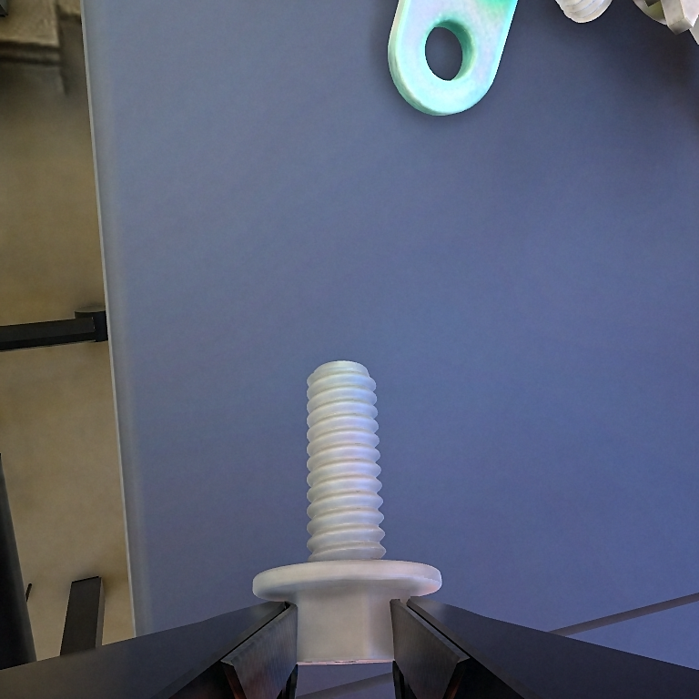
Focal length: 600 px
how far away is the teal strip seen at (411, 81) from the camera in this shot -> Close to 16.9 centimeters.
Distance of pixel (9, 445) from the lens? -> Its depth is about 82.4 centimeters.
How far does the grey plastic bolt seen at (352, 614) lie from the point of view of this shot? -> Roughly 9.5 centimeters from the viewpoint.
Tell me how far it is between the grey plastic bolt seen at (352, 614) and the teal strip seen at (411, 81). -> Roughly 14.0 centimeters in a straight line.
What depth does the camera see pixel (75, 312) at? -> 77.5 centimeters from the camera.
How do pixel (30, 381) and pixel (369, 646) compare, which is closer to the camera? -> Pixel (369, 646), it seems.
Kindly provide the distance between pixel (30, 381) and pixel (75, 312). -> It's about 12.5 centimeters.
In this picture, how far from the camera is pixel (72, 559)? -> The camera is 89.3 centimeters from pixel (72, 559).
